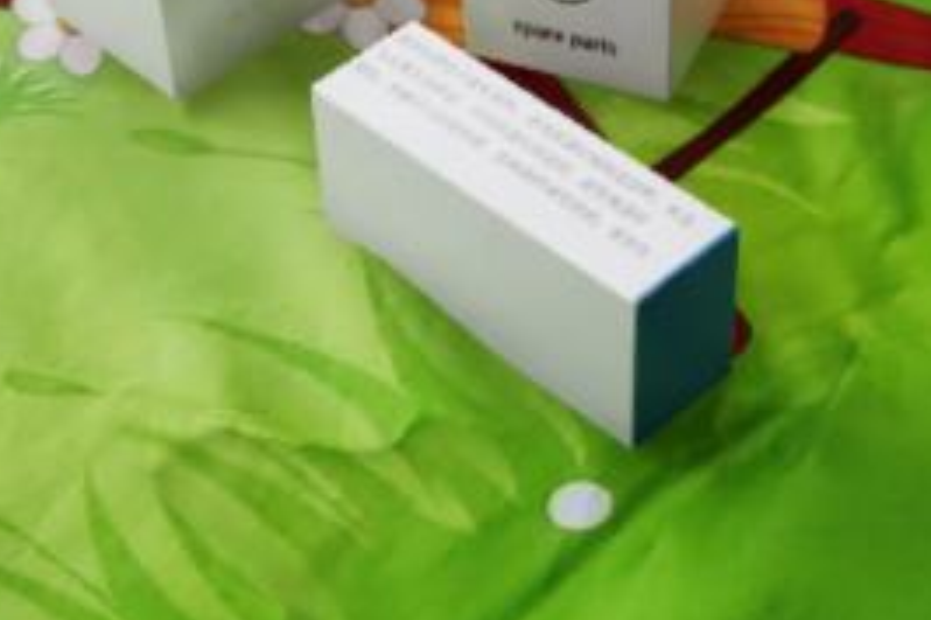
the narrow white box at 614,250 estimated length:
3.2 in
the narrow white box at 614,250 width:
1.5 in
